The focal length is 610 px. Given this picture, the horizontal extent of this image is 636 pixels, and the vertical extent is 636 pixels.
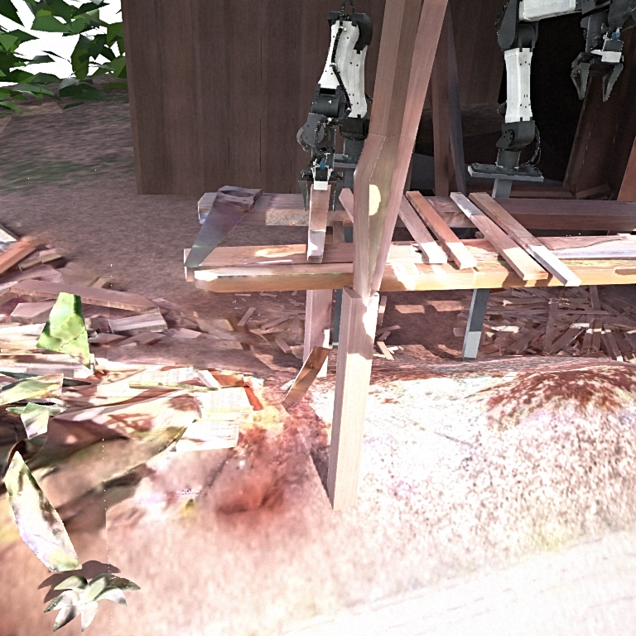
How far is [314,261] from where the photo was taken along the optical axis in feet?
4.287

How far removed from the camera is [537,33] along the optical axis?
1707 mm

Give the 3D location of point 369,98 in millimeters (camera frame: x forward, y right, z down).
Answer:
(1783, 150, -635)

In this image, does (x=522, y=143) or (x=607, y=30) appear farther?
(x=522, y=143)

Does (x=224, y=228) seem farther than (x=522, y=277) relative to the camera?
Yes

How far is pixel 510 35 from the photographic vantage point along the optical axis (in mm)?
1680

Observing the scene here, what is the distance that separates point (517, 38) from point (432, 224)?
0.616 meters

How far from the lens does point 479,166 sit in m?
1.853

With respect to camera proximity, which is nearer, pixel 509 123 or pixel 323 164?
pixel 323 164

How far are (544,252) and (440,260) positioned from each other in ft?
0.813

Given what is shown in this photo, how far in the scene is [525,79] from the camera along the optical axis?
5.646 ft

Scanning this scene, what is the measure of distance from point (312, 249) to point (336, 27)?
59.5cm

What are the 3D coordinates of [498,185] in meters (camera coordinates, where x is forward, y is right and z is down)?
(1.850, 0.542, -0.398)

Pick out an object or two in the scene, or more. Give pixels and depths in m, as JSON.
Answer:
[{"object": "wooden slat", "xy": [403, 210], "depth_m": 1.595}, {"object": "hand saw", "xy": [232, 209], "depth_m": 1.563}]

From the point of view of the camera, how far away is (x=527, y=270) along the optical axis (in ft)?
4.217

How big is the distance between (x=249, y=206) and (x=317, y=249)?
0.316 m

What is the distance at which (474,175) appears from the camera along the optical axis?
1822 millimetres

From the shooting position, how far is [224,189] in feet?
5.511
